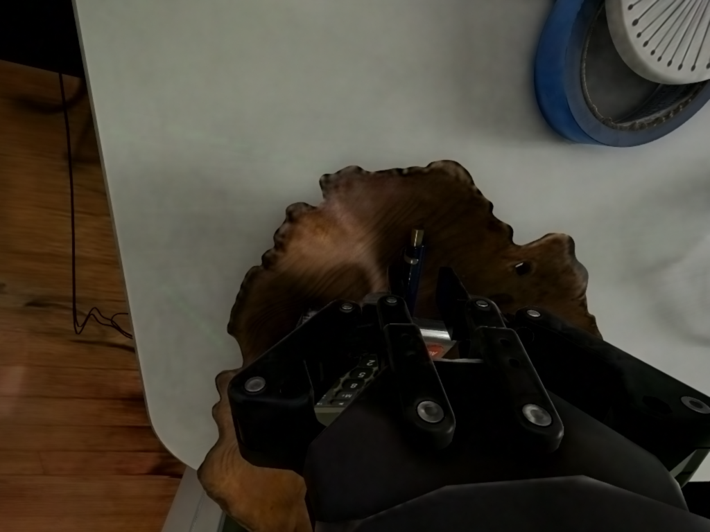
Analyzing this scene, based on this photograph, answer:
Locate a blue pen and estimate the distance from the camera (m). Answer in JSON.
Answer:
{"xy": [414, 258], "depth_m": 0.176}

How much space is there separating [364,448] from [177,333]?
202 mm

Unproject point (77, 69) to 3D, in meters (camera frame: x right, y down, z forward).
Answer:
(-0.300, -0.212, 0.336)

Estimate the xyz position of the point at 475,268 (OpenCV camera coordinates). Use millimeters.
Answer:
(69, 1, 177)

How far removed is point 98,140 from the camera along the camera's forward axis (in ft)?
0.563

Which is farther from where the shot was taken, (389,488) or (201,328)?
(201,328)

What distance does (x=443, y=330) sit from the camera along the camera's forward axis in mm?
193

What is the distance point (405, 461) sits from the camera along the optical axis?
0.069m

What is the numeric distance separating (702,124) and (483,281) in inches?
6.94

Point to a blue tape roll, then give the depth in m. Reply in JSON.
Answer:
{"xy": [577, 124], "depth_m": 0.166}

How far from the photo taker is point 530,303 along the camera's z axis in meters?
0.184

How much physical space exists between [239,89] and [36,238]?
3.568 ft

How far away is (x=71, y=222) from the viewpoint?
33.97 inches

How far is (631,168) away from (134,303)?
1.134 ft

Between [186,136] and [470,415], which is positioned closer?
[470,415]

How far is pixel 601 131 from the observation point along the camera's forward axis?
169mm

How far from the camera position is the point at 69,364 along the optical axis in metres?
1.038

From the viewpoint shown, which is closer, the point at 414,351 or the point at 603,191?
the point at 414,351

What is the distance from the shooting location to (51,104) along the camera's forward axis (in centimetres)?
75.3
